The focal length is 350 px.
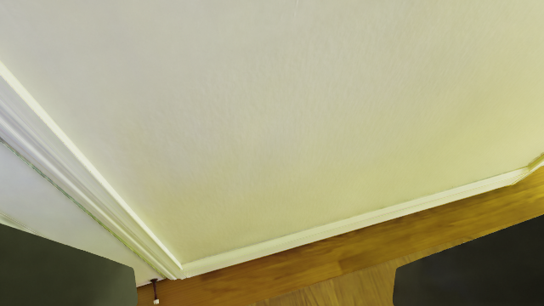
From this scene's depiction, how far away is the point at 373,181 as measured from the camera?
0.952 m

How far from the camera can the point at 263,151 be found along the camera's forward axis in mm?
654

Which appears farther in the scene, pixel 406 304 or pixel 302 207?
pixel 302 207

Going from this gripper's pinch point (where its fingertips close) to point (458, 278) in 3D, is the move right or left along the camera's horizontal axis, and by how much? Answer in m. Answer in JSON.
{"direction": "right", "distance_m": 0.037}

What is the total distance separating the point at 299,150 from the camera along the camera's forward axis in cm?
69.1

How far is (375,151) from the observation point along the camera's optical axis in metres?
0.795

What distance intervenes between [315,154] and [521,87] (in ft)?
1.510

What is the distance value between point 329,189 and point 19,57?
0.710m

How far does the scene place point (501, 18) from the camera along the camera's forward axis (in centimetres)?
52.7

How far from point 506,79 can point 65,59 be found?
758mm

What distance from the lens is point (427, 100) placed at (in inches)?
26.36

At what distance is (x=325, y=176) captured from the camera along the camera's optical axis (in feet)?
2.722

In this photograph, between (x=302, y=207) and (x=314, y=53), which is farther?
(x=302, y=207)

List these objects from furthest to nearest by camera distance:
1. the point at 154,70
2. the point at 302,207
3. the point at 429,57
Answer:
1. the point at 302,207
2. the point at 429,57
3. the point at 154,70

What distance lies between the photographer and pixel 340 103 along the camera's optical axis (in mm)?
593

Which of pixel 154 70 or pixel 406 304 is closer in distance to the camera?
pixel 406 304

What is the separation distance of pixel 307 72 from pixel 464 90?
36.9cm

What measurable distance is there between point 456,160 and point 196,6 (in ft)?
2.938

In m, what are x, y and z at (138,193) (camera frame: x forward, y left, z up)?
(0.650, 0.251, -0.076)

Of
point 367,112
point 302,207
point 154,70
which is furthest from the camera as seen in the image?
point 302,207

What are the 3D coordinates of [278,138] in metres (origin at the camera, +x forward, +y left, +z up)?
(0.629, -0.012, 0.027)

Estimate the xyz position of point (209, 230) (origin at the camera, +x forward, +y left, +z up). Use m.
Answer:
(0.909, 0.164, -0.204)

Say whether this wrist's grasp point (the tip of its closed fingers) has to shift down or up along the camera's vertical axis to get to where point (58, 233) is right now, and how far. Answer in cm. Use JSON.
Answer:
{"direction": "down", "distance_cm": 12.4}

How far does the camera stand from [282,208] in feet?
3.041

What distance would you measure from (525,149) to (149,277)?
1.264m

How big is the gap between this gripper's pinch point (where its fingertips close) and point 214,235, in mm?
887

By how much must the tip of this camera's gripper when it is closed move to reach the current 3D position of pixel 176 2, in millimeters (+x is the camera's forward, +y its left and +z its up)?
(258, 96, 192)
